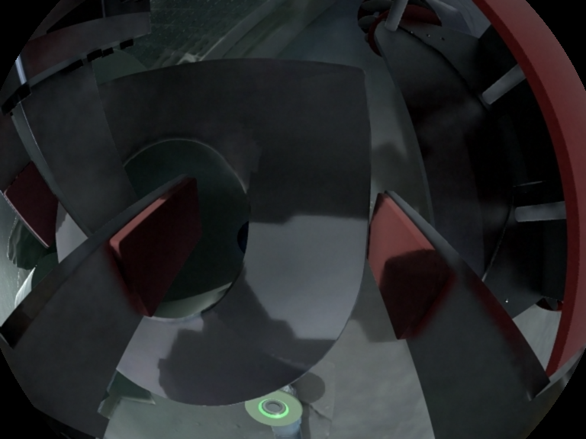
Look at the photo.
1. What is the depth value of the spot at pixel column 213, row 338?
approximately 2.6 inches
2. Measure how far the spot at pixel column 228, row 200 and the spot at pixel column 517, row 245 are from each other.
approximately 16.2 inches
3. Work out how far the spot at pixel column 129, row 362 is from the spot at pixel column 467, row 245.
approximately 13.2 inches
